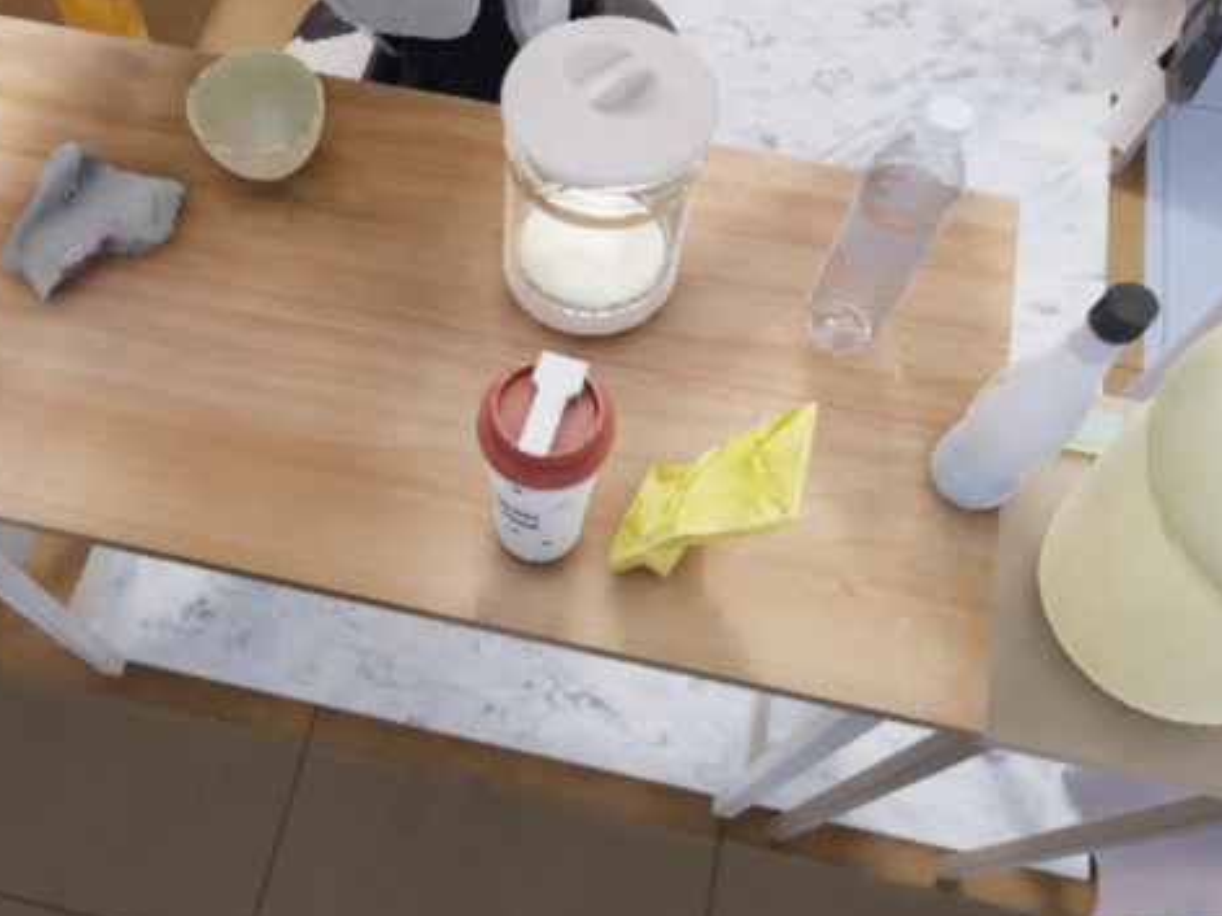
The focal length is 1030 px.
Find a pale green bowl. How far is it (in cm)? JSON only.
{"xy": [245, 125], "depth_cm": 91.2}
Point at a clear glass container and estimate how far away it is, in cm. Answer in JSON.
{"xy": [585, 258], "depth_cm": 76.0}
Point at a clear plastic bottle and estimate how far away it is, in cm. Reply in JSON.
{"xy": [857, 273], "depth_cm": 74.8}
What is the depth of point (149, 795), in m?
1.451
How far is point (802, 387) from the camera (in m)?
0.834
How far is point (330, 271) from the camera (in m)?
0.875
